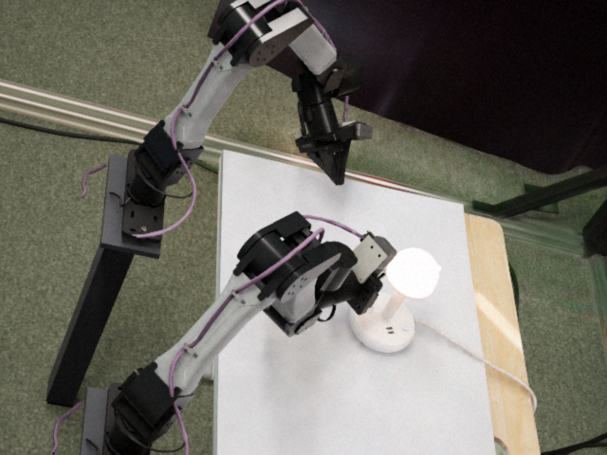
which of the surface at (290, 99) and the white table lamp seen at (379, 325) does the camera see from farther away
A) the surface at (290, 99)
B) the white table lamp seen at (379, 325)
A
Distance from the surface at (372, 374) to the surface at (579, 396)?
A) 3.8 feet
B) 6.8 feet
A
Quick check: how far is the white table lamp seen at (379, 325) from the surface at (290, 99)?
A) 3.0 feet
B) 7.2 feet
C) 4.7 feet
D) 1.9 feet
C
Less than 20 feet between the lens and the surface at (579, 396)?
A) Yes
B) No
A
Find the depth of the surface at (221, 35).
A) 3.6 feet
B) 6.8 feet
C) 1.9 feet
B
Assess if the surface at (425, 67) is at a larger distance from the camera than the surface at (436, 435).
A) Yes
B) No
A
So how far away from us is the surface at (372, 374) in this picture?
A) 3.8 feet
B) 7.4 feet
B
